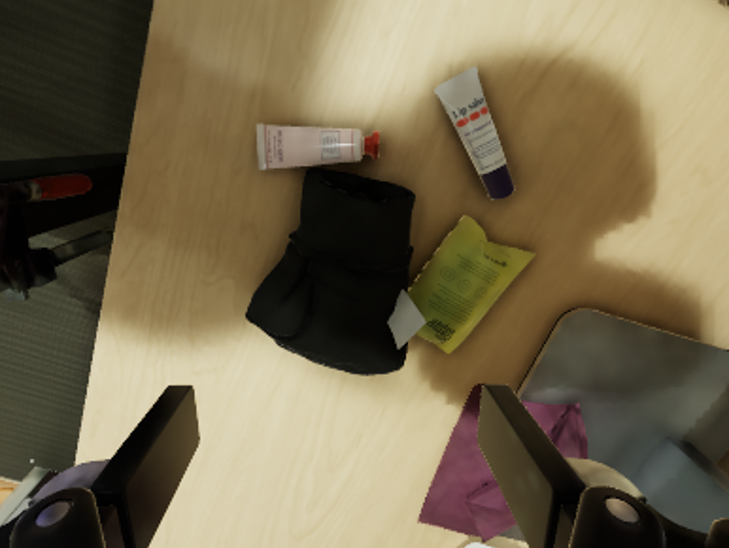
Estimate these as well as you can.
the pink tube seen at (344, 144) actual length - 0.072 m
the pink tube seen at (344, 144) width across - 0.024 m
depth reading for the white tube seen at (471, 106) - 0.222 m
